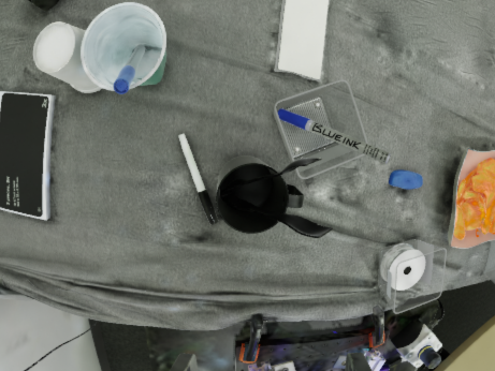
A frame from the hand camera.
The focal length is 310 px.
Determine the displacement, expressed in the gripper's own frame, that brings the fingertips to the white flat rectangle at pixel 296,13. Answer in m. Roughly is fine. right 0.03 m, up 0.33 m, forward 0.28 m
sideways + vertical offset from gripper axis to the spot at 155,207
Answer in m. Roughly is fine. left 0.18 m, up 0.05 m
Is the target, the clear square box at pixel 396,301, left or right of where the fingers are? right
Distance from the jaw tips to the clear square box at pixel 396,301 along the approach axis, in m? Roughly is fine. 0.36 m
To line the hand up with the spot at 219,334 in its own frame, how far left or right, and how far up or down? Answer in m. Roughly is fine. left 0.10 m, down 0.18 m
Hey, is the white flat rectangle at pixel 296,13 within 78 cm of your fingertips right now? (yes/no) yes
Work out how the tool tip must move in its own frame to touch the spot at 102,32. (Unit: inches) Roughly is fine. left 8 in, up 10 in, forward 6 in
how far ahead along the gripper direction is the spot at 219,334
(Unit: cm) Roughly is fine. 37 cm
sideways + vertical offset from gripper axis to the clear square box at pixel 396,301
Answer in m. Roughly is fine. right 0.21 m, down 0.12 m
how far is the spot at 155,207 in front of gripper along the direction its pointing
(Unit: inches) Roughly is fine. 12 in
